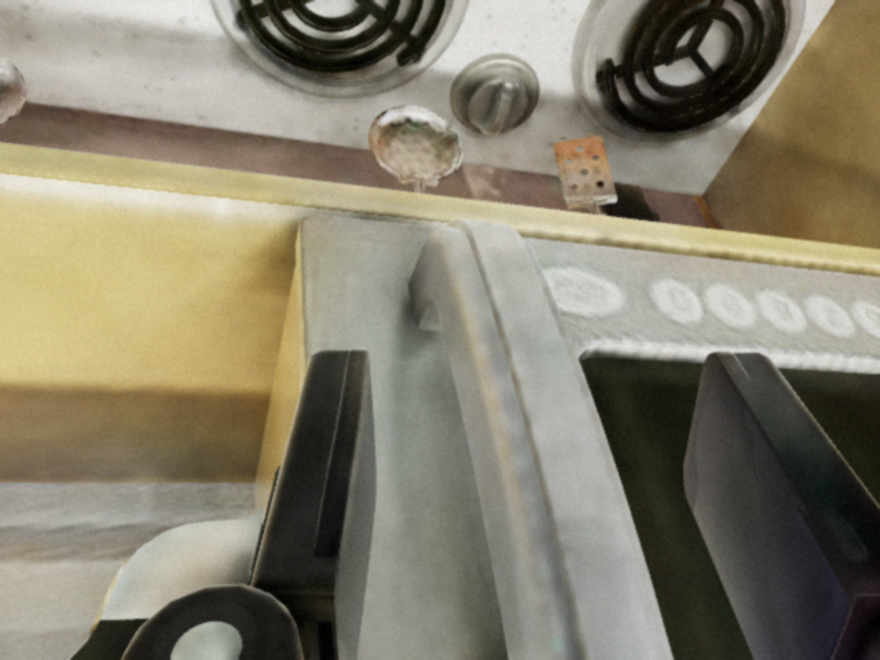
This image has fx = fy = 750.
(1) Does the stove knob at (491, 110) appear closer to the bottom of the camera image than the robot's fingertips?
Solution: No.
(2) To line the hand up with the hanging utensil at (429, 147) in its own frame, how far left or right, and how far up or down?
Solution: 0.02 meters to the left, then 0.05 meters down.
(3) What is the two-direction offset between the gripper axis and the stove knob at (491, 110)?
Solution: 0.02 meters to the right, then 0.05 meters down.
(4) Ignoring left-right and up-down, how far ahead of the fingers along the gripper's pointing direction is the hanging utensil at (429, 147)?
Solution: Around 0.30 meters.
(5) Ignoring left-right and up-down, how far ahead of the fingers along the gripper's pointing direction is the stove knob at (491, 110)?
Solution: Around 0.36 meters.
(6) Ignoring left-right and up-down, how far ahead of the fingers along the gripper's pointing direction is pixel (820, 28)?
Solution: Around 0.39 meters.
